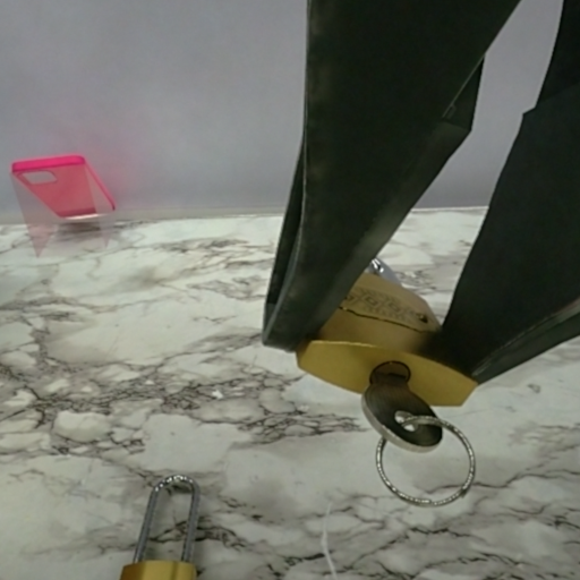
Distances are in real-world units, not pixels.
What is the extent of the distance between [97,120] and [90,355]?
350 mm

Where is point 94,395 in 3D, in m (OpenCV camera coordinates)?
(-0.127, 0.069, 0.312)

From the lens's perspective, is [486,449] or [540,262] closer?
[540,262]

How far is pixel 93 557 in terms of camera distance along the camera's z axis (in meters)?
0.217

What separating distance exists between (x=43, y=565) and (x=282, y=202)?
0.467m

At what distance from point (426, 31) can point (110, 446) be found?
275mm

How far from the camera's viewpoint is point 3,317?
406mm

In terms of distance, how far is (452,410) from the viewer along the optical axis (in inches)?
11.33

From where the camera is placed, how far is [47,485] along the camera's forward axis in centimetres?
25.2

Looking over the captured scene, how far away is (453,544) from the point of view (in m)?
0.219

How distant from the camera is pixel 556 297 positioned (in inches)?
3.65

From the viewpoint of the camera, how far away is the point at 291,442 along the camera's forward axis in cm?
27.2

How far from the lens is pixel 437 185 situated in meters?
0.580

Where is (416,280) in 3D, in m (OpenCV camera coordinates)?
(0.103, -0.008, 0.420)

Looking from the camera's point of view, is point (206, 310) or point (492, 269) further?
point (206, 310)

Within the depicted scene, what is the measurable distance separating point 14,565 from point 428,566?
0.180 meters

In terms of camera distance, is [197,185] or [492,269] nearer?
[492,269]

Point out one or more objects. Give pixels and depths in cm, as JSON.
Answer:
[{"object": "bright pink phone case", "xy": [26, 163], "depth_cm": 46.4}, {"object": "key", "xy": [399, 397], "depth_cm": 9.5}, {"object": "clear stand", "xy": [70, 203], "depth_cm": 48.8}]
